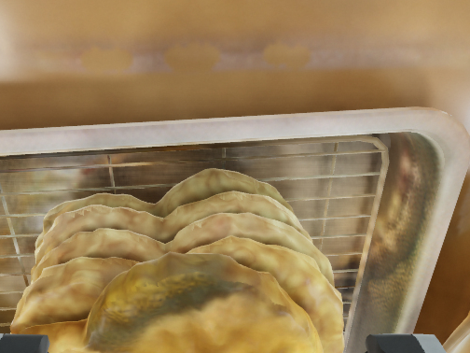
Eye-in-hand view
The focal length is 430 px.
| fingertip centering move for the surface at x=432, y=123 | 90 mm right; 26 mm up |
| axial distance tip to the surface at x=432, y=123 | 80 mm |
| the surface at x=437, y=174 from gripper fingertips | 132 mm |
